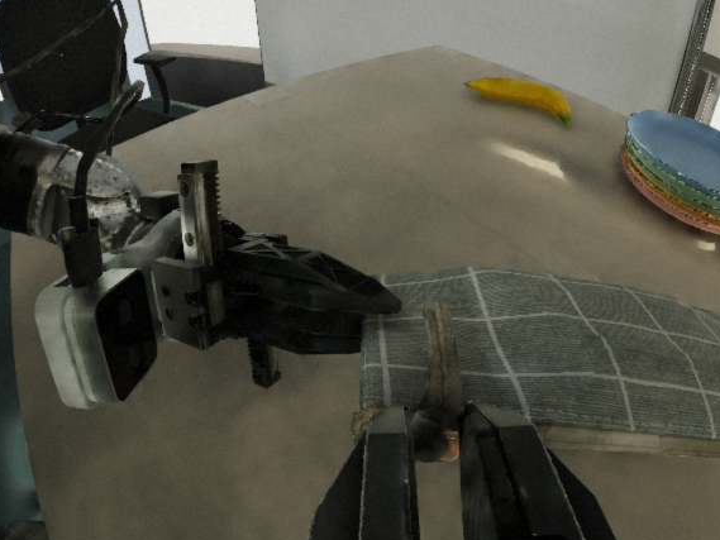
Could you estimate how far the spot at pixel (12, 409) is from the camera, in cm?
112.4 centimeters
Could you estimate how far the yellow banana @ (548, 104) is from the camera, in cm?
55.0 centimeters
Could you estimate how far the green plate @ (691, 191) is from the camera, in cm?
33.0 centimeters
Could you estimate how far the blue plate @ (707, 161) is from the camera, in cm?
39.0 centimeters
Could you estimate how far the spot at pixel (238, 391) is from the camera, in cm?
27.1 centimeters
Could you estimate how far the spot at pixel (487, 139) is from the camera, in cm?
50.3 centimeters
